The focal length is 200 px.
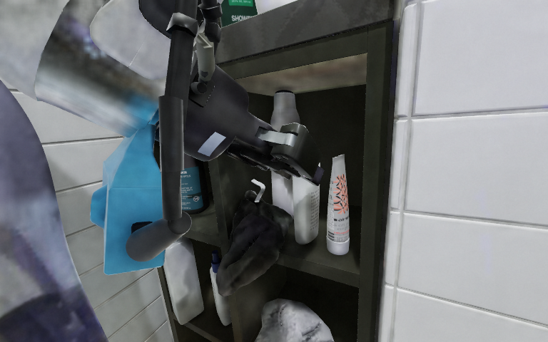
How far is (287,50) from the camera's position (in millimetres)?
210

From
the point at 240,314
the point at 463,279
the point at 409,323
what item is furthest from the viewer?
the point at 240,314

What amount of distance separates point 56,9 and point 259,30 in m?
0.17

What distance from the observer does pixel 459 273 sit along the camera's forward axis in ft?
0.52

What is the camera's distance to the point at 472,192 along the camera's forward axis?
142 mm

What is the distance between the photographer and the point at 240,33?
22.6 cm

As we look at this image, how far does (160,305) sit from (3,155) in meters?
0.42

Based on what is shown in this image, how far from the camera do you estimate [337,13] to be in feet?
0.59

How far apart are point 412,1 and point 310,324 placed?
421 millimetres

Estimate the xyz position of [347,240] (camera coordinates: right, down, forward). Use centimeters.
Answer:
(9.5, 9.0, 26.3)

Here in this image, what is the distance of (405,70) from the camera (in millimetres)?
142

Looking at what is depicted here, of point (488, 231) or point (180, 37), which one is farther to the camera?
point (488, 231)

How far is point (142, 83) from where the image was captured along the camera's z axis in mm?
107

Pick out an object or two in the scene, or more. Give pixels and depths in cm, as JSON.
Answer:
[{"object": "white tube", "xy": [335, 208], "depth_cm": 25.0}, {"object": "white container", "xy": [304, 235], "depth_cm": 28.5}, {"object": "dark cloth", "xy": [247, 260], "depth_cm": 26.7}]

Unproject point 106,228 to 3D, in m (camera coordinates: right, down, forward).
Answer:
(-0.065, 0.022, 0.079)

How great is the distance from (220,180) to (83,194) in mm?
249

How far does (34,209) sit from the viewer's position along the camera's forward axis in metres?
0.23

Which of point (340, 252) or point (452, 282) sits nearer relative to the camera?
point (452, 282)
